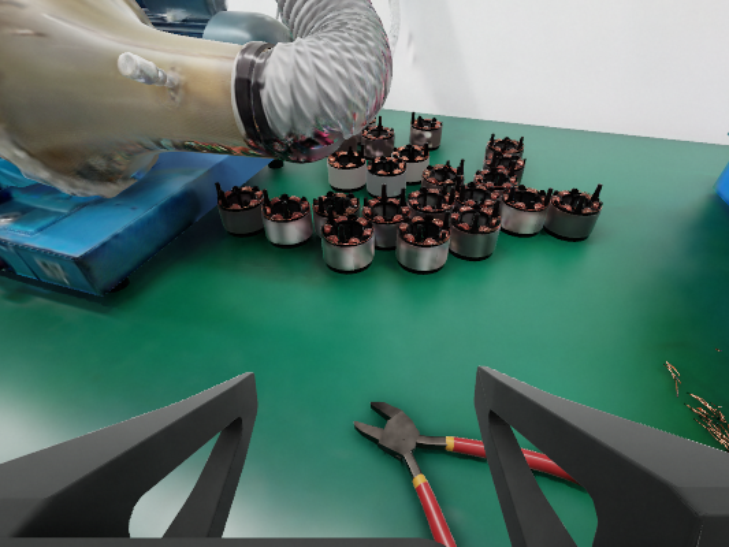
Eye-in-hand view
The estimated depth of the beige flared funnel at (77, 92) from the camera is 27.0 cm.
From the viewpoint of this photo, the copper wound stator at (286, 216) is 36.1 cm away.
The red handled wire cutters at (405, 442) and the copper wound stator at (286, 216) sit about 23.0 cm from each other.
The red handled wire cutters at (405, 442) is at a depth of 21.8 cm.
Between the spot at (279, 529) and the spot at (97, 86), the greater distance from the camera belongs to the spot at (97, 86).
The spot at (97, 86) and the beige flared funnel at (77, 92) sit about 1.5 cm from each other.
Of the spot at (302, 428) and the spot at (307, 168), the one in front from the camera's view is the spot at (302, 428).
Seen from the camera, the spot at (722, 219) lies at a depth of 41.7 cm.
